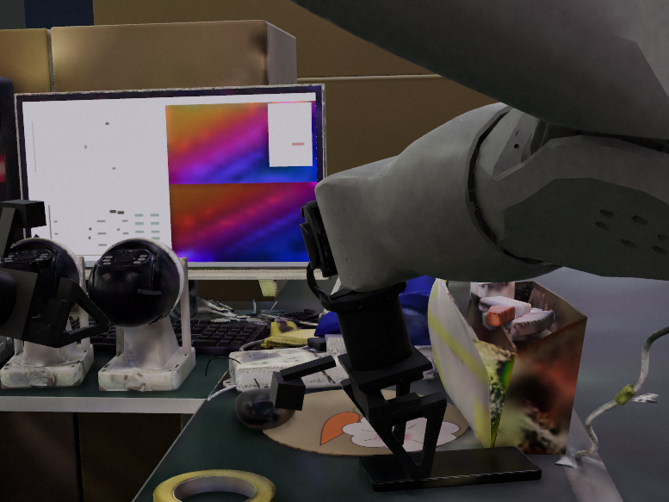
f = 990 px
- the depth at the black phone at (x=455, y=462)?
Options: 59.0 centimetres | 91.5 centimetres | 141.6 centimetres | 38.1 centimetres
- 91.5 centimetres
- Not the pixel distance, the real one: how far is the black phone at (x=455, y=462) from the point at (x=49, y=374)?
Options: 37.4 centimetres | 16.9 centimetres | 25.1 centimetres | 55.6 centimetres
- 55.6 centimetres
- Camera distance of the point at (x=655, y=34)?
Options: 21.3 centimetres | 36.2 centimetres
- 36.2 centimetres
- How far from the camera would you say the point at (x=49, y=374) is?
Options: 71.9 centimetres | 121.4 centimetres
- 121.4 centimetres
